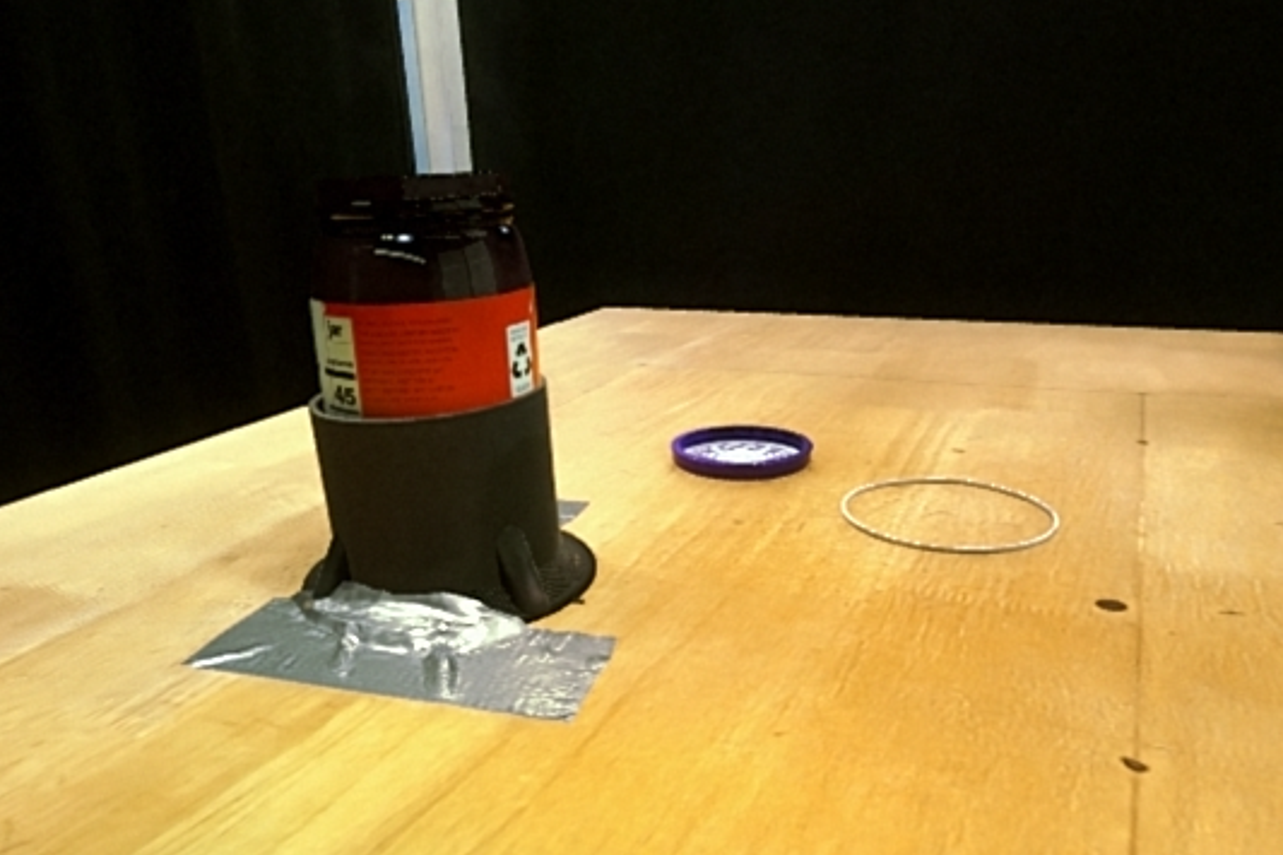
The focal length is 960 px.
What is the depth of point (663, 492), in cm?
42.0
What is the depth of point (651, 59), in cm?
90.4
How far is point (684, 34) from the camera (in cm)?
88.0
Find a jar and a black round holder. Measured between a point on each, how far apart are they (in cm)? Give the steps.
Jar: at (417, 335), depth ≈ 28.0 cm
Black round holder: at (485, 509), depth ≈ 30.1 cm
Gap across the image ≈ 5.3 cm
Depth gap = 30.1 − 28.0 = 2.1 cm
Total distance = √(gap across the image² + depth gap²) = √(5.3² + 2.1²) = 5.7 cm
